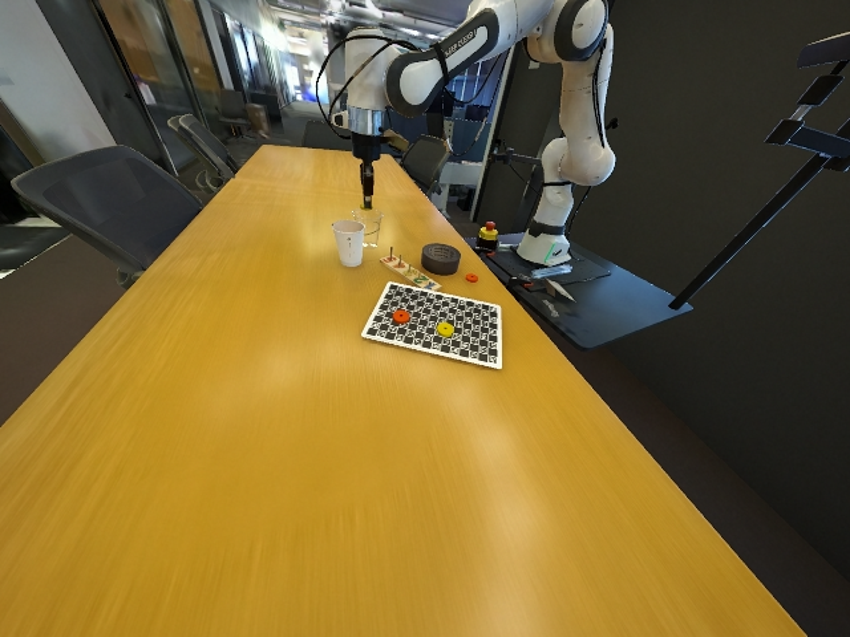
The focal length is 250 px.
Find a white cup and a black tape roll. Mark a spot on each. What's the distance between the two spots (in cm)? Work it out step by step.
White cup: at (344, 235), depth ≈ 66.4 cm
Black tape roll: at (437, 252), depth ≈ 81.8 cm
Gap in the image plane ≈ 25.2 cm
Depth gap = 81.8 − 66.4 = 15.4 cm
Distance = √(gap in the image plane² + depth gap²) = √(25.2² + 15.4²) = 29.5 cm
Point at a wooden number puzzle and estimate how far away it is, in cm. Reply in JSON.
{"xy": [429, 285], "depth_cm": 69.5}
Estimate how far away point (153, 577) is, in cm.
25.7
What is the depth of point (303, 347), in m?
0.500
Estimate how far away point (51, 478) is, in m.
0.305
